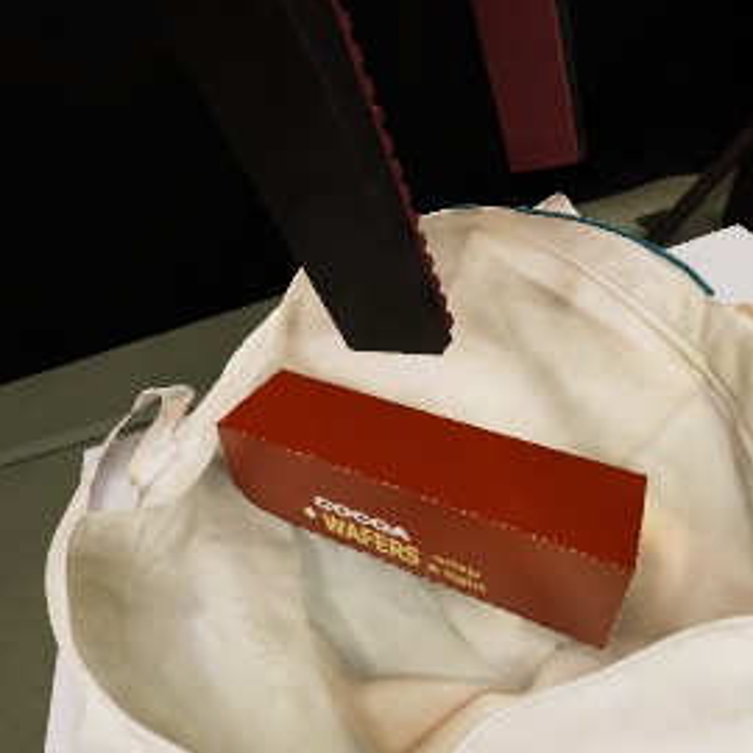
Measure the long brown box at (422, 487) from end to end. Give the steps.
Actual size ≈ 17.8 cm
Opposite edges: (226, 413), (635, 567)
Size in the image = sqrt((635 - 226)^2 + (567 - 413)^2) = 437 px
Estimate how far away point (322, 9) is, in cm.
6.5
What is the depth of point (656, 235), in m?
1.333
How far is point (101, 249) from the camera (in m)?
1.207
